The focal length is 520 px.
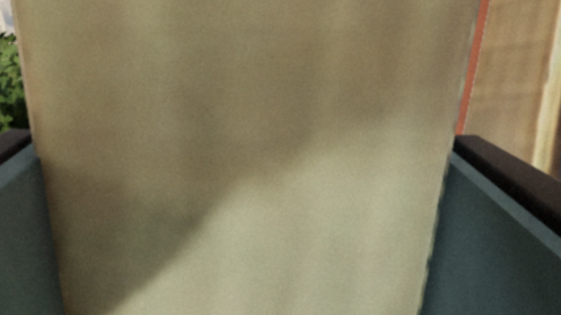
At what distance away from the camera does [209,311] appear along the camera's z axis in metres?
0.069

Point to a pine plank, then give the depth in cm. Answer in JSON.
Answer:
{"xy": [539, 100], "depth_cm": 23.8}

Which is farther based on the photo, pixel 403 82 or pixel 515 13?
pixel 515 13

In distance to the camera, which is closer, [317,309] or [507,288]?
[507,288]

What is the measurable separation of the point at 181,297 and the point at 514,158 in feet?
0.144

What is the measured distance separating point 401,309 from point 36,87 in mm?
53

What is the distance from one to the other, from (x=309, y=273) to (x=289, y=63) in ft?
0.091

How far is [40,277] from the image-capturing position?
6.0 cm

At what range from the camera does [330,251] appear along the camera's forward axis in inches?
2.60

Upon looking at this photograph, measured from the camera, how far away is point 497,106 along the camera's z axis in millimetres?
255

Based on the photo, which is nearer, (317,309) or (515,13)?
(317,309)

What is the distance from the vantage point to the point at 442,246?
65 mm

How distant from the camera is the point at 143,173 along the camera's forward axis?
0.060m

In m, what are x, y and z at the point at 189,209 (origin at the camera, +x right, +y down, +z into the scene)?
(-0.011, 0.006, 0.063)

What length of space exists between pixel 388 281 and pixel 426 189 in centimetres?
1.4

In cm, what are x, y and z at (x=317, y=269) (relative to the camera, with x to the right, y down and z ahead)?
(0.5, 1.4, 6.7)

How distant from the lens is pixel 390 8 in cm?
5.4

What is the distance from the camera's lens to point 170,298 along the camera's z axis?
0.068m
